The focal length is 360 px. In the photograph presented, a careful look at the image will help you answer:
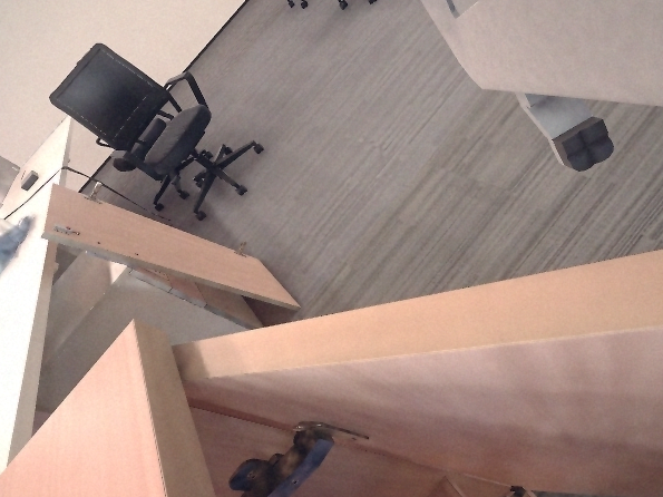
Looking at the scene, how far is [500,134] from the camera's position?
49.71 inches

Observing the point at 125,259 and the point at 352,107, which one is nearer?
the point at 125,259

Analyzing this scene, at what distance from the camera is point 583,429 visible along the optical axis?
0.169 m

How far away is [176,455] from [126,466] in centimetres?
1.8

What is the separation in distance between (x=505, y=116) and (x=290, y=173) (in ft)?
3.599

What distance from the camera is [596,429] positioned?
166 mm

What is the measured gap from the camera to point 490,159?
123.1 centimetres

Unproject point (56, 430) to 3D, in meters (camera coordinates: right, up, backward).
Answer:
(-0.118, -0.078, -0.159)

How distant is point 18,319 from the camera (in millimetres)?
847

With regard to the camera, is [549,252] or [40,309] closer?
[40,309]

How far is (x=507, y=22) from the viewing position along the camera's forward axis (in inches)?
4.60

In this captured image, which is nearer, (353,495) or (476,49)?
(476,49)

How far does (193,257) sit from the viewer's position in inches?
49.83

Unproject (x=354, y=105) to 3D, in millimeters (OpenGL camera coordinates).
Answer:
(127, 770, -1954)

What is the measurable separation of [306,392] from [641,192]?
3.627ft

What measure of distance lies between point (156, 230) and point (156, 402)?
133.2 centimetres

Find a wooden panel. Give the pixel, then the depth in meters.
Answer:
(166,250), 1.197 meters

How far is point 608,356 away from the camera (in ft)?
0.296
